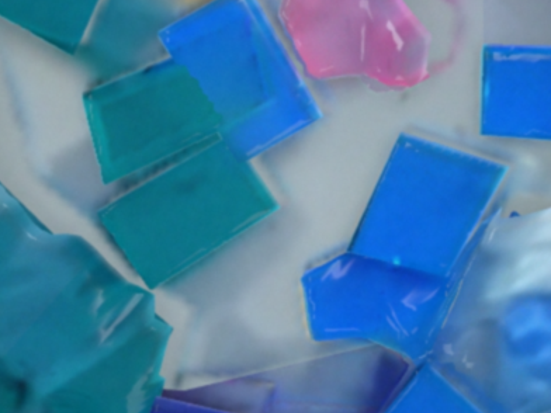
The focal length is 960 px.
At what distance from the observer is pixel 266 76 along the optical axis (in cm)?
40.5

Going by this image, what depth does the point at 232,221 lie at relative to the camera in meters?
0.40

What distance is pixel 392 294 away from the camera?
16.01 inches

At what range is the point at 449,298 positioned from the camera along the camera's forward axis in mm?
398

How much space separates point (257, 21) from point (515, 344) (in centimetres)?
17.5

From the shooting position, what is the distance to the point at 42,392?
373 mm

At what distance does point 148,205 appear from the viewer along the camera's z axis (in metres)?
0.39

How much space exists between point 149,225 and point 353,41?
0.12 meters

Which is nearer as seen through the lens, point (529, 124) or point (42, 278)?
point (42, 278)

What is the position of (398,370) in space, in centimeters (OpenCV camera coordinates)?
(5.3, 7.1, 41.2)

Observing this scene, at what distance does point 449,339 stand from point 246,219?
9.8cm

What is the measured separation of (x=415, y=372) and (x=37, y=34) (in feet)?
0.69

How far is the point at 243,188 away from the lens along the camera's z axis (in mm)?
401

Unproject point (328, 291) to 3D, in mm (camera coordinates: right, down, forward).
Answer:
(22, 36, 402)

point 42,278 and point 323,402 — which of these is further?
point 323,402

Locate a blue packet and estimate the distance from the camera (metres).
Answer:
(527,59), 0.424 metres

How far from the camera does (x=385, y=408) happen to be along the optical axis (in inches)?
16.00
